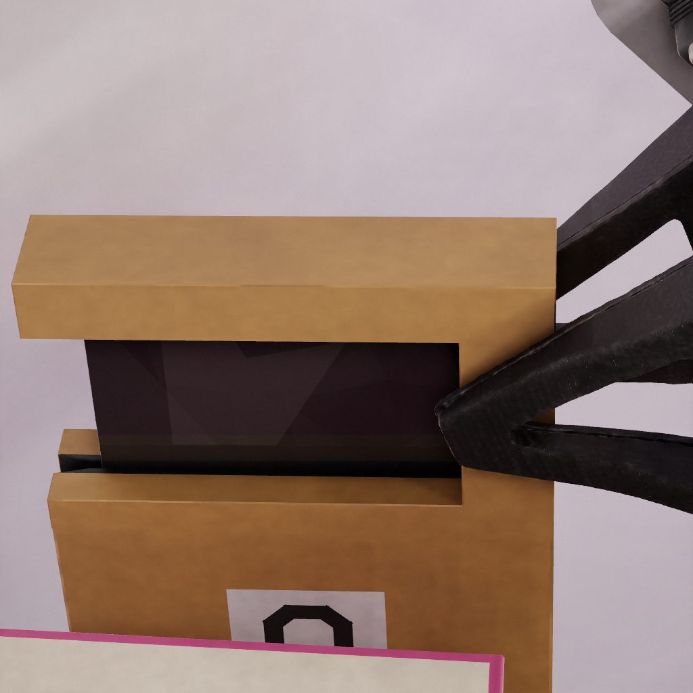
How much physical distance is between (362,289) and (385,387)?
38 mm

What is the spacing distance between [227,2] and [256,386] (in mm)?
163

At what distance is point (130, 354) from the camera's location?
544 mm

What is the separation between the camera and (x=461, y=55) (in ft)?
2.294

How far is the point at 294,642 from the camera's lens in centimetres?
58.1

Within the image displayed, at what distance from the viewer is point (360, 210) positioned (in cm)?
72.8

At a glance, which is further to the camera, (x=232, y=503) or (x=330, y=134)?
(x=330, y=134)

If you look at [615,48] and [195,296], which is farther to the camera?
[615,48]

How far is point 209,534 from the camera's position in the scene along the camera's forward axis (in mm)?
561

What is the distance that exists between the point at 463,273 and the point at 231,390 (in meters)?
0.065

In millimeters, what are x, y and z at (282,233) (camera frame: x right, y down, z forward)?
(-13, -24, 528)

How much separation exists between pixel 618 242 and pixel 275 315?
0.247 feet

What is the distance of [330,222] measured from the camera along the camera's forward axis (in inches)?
20.86

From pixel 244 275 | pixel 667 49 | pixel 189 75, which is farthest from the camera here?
pixel 189 75

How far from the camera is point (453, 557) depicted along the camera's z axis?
56.0 cm

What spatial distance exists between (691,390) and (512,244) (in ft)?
0.942

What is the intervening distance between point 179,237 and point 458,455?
7.5 centimetres

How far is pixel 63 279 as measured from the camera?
519 millimetres

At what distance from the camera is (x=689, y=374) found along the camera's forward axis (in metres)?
0.555

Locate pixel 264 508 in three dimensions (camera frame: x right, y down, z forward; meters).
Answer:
(-0.018, 0.036, 0.555)

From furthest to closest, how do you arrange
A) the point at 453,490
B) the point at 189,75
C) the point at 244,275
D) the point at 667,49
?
the point at 189,75, the point at 453,490, the point at 244,275, the point at 667,49

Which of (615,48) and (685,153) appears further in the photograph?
(615,48)

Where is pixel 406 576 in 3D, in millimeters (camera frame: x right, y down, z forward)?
(13, 52, 565)
